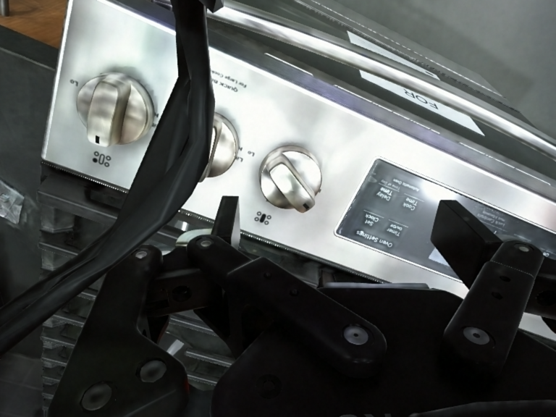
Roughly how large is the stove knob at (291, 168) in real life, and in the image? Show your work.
True span ~ 5.2 cm
Endpoints: (283, 208), (296, 145)
Span in pixels = sqrt((296 - 283)**2 + (208 - 145)**2) = 64 px
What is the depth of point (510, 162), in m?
0.450
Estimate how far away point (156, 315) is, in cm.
11.1
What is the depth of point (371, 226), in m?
0.322
